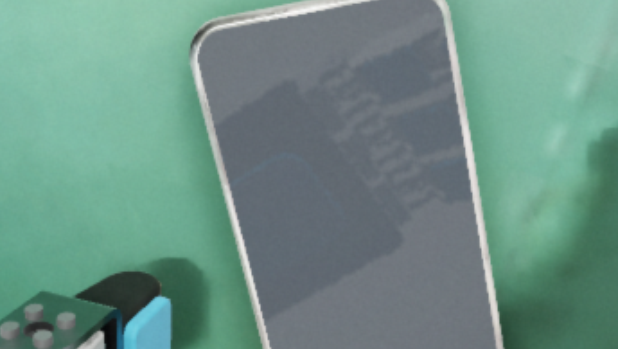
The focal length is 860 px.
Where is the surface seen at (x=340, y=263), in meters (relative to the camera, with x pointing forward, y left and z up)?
(0.262, -0.010, -0.027)

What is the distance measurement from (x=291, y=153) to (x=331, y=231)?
2.7 cm

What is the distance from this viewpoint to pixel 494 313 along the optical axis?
271 millimetres

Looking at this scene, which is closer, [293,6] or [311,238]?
[293,6]

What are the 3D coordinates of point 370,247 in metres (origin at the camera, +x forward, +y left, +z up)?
(0.261, -0.019, -0.022)

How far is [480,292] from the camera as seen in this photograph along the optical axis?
26.7cm

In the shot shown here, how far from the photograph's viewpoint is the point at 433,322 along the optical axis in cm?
27.0

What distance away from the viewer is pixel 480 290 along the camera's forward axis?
0.877 feet

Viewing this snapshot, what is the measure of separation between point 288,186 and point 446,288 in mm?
60

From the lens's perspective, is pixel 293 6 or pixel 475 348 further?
pixel 475 348

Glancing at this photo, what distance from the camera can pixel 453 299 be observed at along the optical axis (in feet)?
0.878

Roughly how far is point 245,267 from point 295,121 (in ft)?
0.158

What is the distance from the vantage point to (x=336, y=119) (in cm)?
24.7

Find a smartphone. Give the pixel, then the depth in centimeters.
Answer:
[349,99], 24.5 centimeters

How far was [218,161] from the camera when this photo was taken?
9.82 inches

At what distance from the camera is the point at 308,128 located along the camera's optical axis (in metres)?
0.248

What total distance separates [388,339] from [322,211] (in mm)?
48
